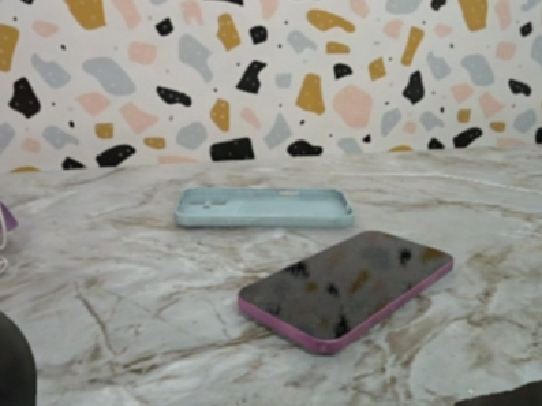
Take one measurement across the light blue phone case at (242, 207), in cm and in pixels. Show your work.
True size ≈ 15.7 cm
Endpoints: (175, 207), (352, 207)
Apparent size = 352 − 175 = 177 px
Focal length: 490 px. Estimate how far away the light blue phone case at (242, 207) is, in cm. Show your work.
Distance from the camera = focal length × true size / apparent size = 490 × 15.7 / 177 = 43.5 cm
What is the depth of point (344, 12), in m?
0.624
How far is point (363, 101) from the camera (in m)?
0.670
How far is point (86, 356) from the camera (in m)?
0.243
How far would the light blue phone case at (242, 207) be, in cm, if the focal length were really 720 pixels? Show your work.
Distance from the camera = focal length × true size / apparent size = 720 × 15.7 / 177 = 63.9 cm
